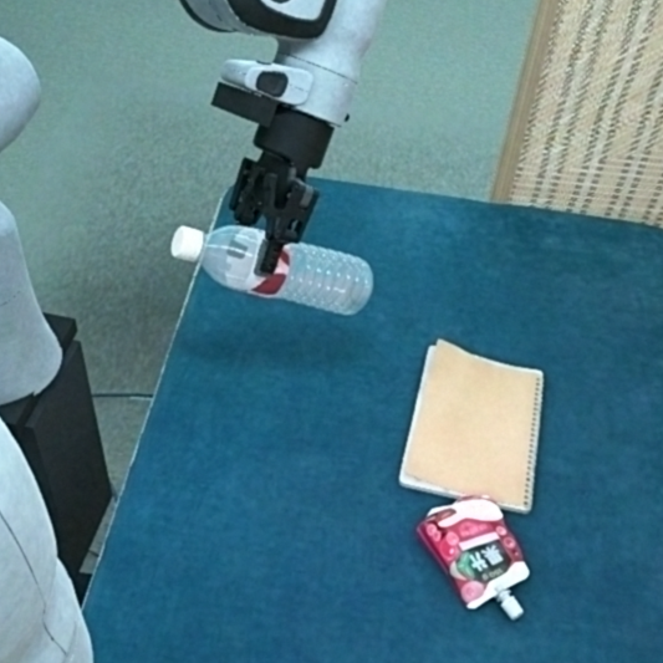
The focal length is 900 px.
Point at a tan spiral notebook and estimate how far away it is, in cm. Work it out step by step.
Location: (452, 449)
Endpoints: (414, 411), (538, 439)
Span in pixels = √((538 − 414)² + (439 − 411)²) = 127 px
Physical span ≈ 15.1 cm
Distance from the camera = focal length × physical span ÷ span in pixels = 900 × 15.1 ÷ 127 = 107.0 cm
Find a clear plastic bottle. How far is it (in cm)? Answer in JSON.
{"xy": [338, 278], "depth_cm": 97.3}
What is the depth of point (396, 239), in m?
1.31
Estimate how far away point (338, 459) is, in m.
1.04
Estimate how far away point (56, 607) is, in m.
0.33
